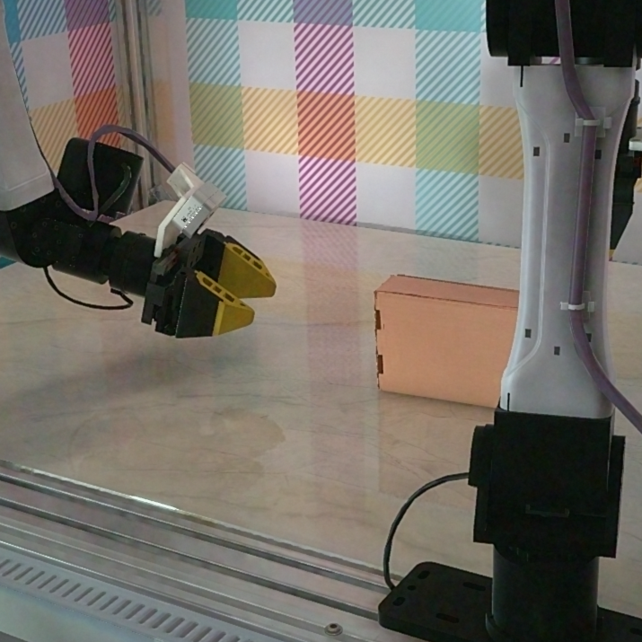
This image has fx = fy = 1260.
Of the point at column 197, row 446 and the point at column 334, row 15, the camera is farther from the point at column 334, row 15.
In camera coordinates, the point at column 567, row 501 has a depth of 0.722 meters.
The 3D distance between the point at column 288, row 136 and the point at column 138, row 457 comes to 0.742 meters.
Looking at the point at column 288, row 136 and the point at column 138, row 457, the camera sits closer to the point at column 138, row 457.
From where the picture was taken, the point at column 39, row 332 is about 1.330 meters away.
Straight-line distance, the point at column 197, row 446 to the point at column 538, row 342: 0.439 meters.
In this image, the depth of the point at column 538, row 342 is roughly 0.706 meters.
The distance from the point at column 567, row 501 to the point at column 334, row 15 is 1.013 meters.
